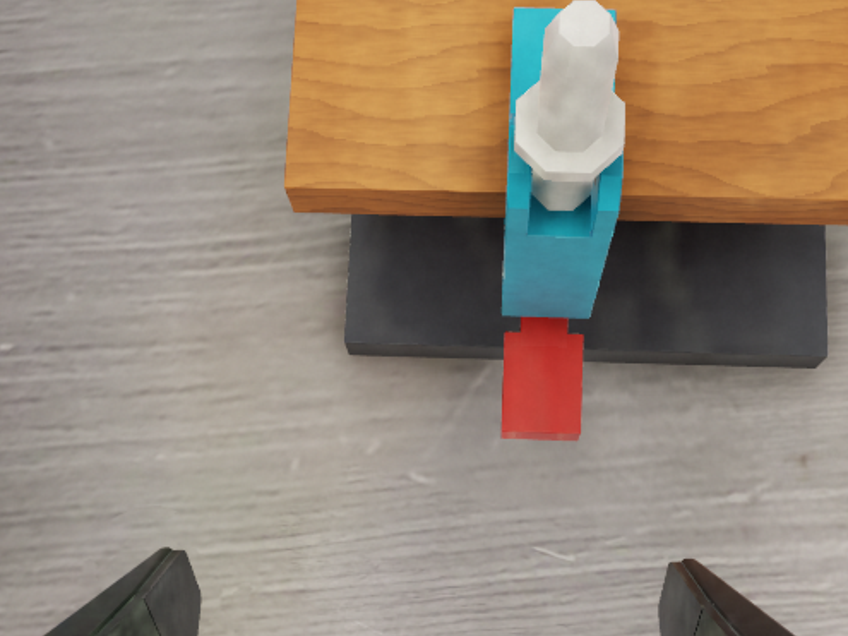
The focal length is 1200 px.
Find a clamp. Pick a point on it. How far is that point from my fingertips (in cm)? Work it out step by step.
Where the fingertips would meet: pixel (416, 557), depth ~ 14.3 cm
Clamp: pixel (590, 119), depth ~ 20.8 cm
Ahead = object depth - fingertip depth = 20.8 - 14.3 = 6.5 cm
Right of the fingertips ~ 2.9 cm
Down from the fingertips ~ -7.1 cm
Distance = sqrt(ahead**2 + right**2 + down**2) = sqrt(6.5**2 + 2.9**2 + (-7.1)**2) = 10.1 cm
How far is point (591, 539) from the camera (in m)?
0.377
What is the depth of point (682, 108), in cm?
26.4
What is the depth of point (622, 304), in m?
0.377
